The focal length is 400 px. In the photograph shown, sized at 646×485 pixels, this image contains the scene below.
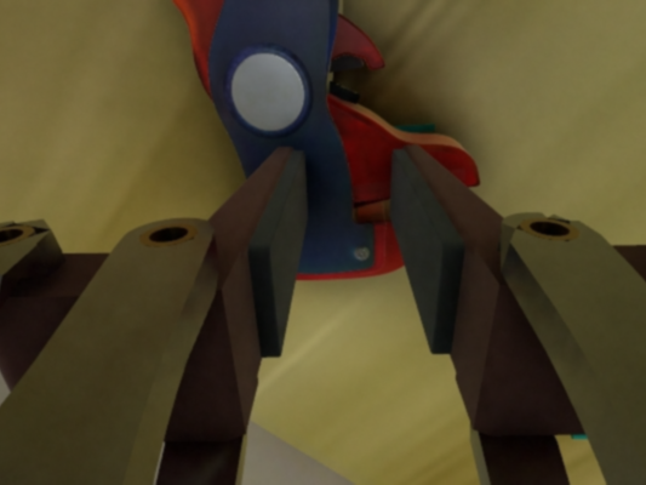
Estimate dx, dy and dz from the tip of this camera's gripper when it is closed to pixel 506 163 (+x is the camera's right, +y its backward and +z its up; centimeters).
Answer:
(5.2, -1.7, 1.0)

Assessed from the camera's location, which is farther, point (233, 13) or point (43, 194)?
point (43, 194)

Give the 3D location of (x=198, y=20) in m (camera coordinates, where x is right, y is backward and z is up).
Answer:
(-0.030, -0.100, 0.054)

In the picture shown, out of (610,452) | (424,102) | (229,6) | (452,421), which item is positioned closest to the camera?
(610,452)

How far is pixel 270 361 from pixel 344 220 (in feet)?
0.283

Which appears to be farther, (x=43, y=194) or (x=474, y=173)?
(x=43, y=194)

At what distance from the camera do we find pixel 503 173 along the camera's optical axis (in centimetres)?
12.9

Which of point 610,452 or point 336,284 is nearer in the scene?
point 610,452

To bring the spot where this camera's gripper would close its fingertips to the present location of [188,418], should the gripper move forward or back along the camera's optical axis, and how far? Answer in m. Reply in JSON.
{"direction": "back", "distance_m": 0.060}

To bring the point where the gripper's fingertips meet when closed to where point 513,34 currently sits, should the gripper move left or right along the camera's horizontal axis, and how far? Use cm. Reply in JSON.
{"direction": "right", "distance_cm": 4.7}

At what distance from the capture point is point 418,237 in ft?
0.232

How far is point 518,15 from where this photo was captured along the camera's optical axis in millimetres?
109

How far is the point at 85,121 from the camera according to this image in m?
0.135

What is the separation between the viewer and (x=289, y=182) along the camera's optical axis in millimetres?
81

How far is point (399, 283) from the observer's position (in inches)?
5.94

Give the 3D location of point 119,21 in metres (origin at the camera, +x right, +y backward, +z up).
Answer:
(-0.059, -0.120, 0.065)

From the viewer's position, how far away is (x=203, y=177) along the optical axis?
0.457 feet

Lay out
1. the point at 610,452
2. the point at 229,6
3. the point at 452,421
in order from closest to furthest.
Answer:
the point at 610,452 < the point at 229,6 < the point at 452,421

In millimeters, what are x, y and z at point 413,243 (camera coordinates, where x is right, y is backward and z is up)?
(17, -76, 0)

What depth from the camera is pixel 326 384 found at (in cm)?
17.7

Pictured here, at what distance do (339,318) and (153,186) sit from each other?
0.277 feet

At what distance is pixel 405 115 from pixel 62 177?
4.69 inches

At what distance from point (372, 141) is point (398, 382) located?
0.366ft

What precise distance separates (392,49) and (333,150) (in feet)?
0.121

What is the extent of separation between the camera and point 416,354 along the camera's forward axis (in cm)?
16.5

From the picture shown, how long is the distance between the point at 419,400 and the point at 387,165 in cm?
11.6

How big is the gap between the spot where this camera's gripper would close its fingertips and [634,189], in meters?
0.097
